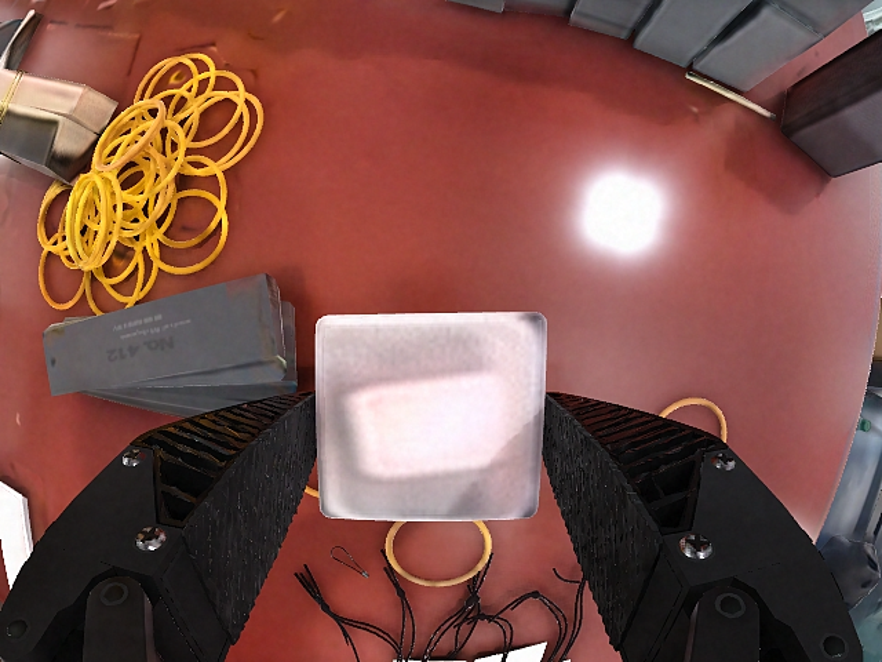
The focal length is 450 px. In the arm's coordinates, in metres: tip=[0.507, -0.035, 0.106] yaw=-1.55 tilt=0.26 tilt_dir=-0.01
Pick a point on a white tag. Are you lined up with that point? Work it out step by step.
White tag: at (525, 655)
Going straight down, the gripper lands at: (432, 374)
Error right in the image ≈ 0.048 m
Error up in the image ≈ -0.152 m
Image right, in the arm's axes = (cos(yaw), sin(yaw)) = (cos(-1.55), sin(-1.55)) = (0.021, -1.000)
Image up, in the arm's axes = (-sin(yaw), cos(yaw)) = (1.000, 0.021)
Move = error right × image right + error up × image up = 0.048 × (0.021, -1.000) + (-0.152) × (1.000, 0.021) = (-0.151, -0.051) m
Target = tip + move = (0.507, -0.035) + (-0.151, -0.051) = (0.356, -0.086) m
Distance to move = √((-0.151)² + (-0.051)²) = 0.159 m
Lined up (within 0.02 m)? 0.159 ≥ 0.02, so no
